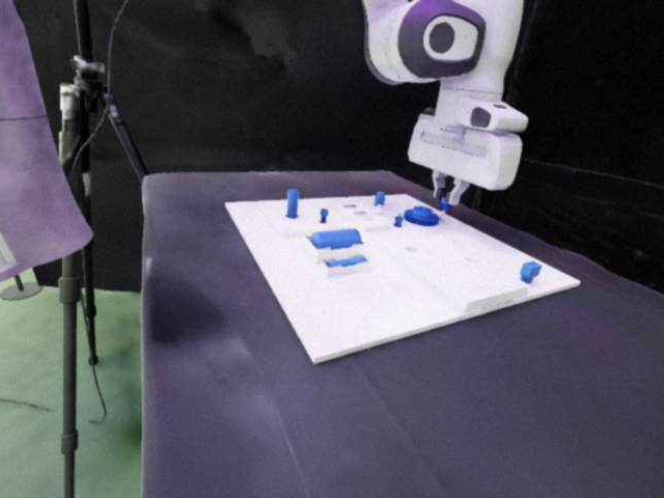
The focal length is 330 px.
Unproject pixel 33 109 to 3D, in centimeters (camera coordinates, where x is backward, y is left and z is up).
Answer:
(-34.0, 29.2, 13.7)

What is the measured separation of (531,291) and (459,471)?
269 mm

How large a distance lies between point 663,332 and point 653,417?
0.162 m

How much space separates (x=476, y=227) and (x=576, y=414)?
0.401 metres

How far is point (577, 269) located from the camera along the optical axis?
476mm

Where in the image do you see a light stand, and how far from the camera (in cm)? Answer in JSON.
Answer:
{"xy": [73, 107], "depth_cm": 62.6}

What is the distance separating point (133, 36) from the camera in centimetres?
112.5

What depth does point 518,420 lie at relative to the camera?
9.28 inches

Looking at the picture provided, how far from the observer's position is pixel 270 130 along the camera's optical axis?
1.195 meters

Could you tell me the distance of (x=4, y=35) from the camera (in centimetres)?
30.4

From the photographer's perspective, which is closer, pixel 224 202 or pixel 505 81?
pixel 224 202

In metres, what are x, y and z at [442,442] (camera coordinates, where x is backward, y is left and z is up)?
(-0.216, -0.073, -0.127)

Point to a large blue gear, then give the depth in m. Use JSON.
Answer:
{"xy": [423, 213], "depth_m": 0.565}

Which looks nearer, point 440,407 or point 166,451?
point 166,451

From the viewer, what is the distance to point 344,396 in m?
0.243

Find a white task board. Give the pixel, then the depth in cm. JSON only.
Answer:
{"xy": [326, 307], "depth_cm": 32.8}

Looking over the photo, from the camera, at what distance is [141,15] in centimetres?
109.7

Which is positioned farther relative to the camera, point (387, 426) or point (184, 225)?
point (184, 225)

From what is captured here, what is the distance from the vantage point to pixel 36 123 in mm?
345

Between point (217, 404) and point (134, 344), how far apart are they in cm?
125.4
